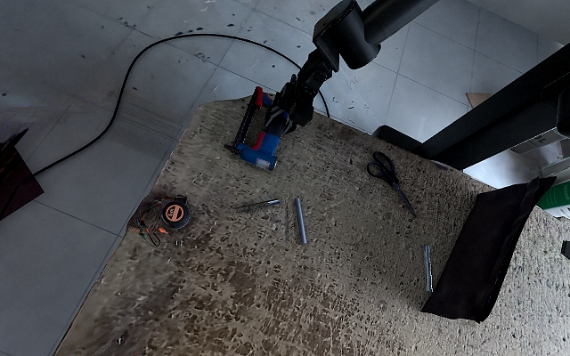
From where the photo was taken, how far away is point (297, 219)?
0.749 metres

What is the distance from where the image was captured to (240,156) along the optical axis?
740 millimetres

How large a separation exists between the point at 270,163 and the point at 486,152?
0.978m

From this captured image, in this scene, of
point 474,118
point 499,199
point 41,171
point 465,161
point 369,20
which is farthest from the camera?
point 41,171

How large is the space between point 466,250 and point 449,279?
0.093 m

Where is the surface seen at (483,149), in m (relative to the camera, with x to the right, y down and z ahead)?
(0.818, -0.119, 1.157)

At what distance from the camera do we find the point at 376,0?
1.787 feet

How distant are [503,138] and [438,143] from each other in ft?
0.984

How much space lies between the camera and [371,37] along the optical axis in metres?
0.557

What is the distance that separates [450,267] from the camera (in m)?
0.760

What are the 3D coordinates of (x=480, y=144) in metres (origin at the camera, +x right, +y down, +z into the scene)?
(0.797, -0.136, 1.143)

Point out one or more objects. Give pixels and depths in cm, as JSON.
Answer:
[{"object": "blue staple gun", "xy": [272, 132], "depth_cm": 76.6}, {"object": "staple strip", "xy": [428, 276], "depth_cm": 76.5}, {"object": "black handled scissors", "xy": [390, 178], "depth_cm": 83.1}, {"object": "black tape measure", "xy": [172, 211], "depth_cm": 65.5}]

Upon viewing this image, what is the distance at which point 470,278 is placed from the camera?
672 mm

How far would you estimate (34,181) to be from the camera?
1.435 m

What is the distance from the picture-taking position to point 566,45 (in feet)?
2.857

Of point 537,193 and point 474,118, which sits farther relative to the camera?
point 474,118

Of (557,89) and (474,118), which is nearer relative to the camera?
(557,89)

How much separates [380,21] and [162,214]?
616 mm
